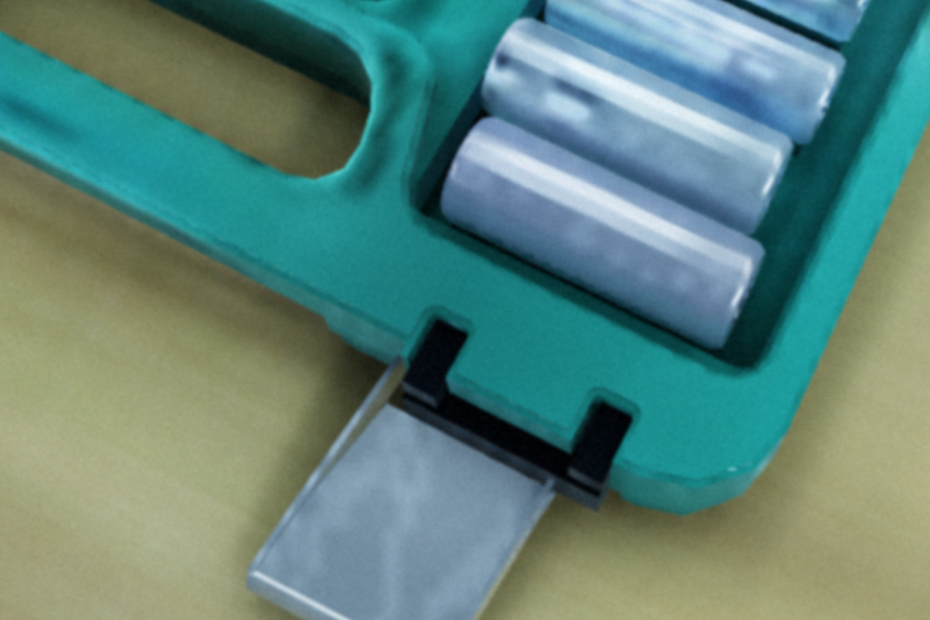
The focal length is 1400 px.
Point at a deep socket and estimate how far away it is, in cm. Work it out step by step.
Pixel: (633, 268)
Opposite edges: (452, 159), (746, 301)
Size in the image = √((746 − 452)² + (301 − 159)²) = 326 px
True size ≈ 4.9 cm
Depth = focal length × true size / size in the image = 1400 × 4.9 / 326 = 21.0 cm
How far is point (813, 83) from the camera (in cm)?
22.1
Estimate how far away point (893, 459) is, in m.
0.228
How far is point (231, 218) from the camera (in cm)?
21.5
